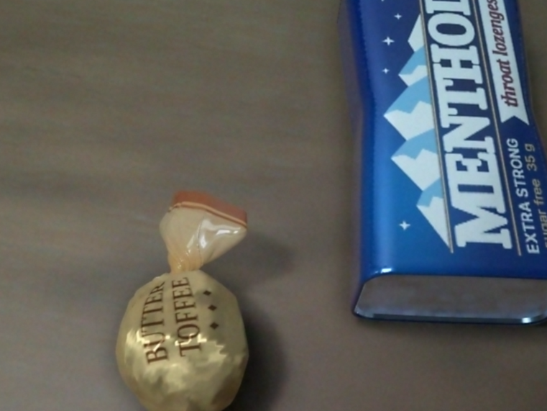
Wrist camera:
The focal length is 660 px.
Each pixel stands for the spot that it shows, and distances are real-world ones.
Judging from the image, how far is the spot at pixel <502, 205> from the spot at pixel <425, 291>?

About 20 mm, straight-line.

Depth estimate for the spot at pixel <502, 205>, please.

Looks like 115 mm.

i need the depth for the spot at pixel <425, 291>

Roughly 118 mm.

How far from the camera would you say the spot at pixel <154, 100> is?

Close to 154 mm.

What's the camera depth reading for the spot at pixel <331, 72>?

Roughly 160 mm.

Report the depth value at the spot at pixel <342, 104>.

Maybe 155 mm.

